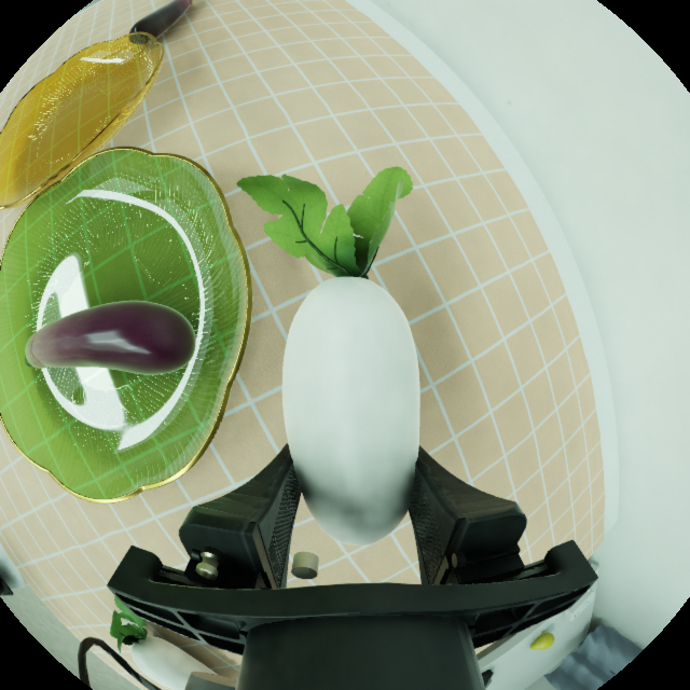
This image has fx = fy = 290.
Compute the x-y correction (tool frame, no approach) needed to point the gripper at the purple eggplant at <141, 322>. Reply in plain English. Needs 4.5in to the left and 2.6in up to point at the purple eggplant at <141, 322>.
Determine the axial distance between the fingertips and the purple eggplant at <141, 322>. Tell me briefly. Roughly 0.6in ahead of the tips.
